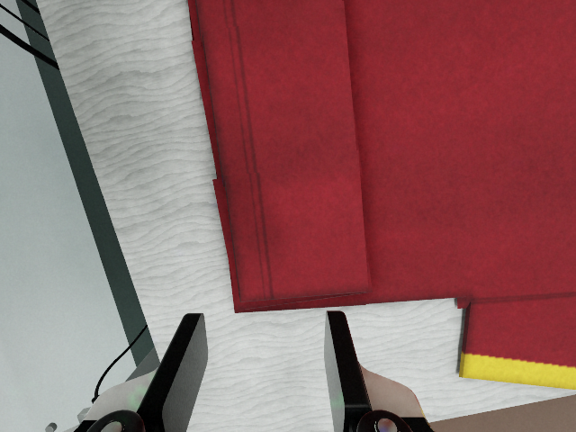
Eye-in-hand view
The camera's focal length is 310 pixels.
camera-to-point at column 265, row 241 distance ... 170 mm
camera depth of the point at column 221, row 220 ... 176 mm
camera proximity the point at column 267, row 418 vs the point at column 555, row 262 ... the point at column 555, row 262
line length the point at column 221, row 220 to the point at column 113, row 106 ... 90 mm
the point at column 432, row 13 range from camera ... 158 mm
